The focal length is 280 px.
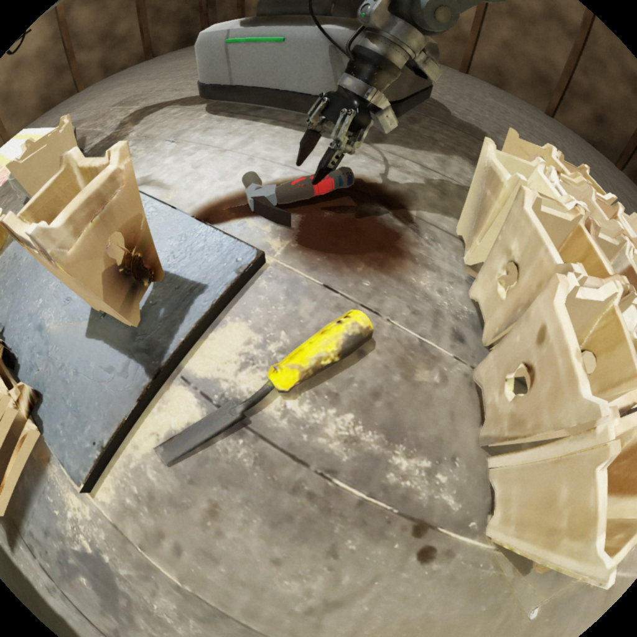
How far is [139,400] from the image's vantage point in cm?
22.7

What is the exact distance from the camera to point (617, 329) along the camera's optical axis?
148mm

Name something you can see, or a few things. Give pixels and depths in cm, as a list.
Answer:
- chisel (293,373): 24.6 cm
- wooden box (557,360): 14.6 cm
- hammer (292,193): 37.2 cm

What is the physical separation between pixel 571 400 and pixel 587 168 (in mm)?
523

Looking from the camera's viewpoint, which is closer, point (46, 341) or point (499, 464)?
point (499, 464)

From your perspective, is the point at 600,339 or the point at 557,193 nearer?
the point at 600,339

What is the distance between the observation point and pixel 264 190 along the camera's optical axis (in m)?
0.370

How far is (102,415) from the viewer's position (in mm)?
215

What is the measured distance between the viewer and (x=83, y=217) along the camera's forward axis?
153mm

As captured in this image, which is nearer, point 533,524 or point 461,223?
point 533,524

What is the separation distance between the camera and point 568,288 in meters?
0.148

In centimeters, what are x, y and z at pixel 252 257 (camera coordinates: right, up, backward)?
(-7.6, 7.0, -31.5)

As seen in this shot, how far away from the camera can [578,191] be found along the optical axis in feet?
0.865

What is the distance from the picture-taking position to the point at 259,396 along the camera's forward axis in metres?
0.244

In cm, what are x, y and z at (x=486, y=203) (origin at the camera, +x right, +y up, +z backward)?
(20.4, 14.0, -28.3)

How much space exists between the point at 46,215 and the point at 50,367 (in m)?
0.178

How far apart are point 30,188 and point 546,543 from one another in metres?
0.785

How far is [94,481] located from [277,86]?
0.712m
